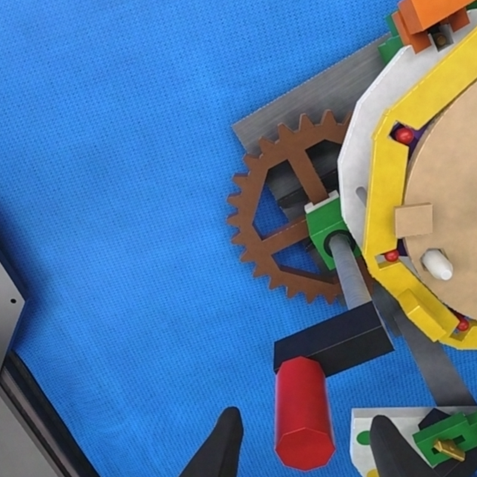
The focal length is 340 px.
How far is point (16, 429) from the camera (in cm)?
31.9
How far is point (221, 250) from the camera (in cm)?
26.1
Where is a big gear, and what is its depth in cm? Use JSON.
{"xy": [299, 161], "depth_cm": 21.3}
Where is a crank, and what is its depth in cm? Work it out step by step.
Pixel: (350, 349)
Edge pixels: (276, 452), (366, 288)
Apparent span = sqrt((366 - 276)^2 + (452 - 288)^2) = 187 px
Actual span: about 6.4 cm
Depth = focal length * actual span / apparent span = 340 * 6.4 / 187 = 11.6 cm
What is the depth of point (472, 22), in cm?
14.5
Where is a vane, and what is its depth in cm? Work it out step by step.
Pixel: (433, 255)
Edge pixels: (425, 252), (450, 278)
Apparent span = sqrt((450 - 425)^2 + (278 - 252)^2) = 36 px
Actual span: about 1.4 cm
Depth = focal length * actual span / apparent span = 340 * 1.4 / 36 = 13.2 cm
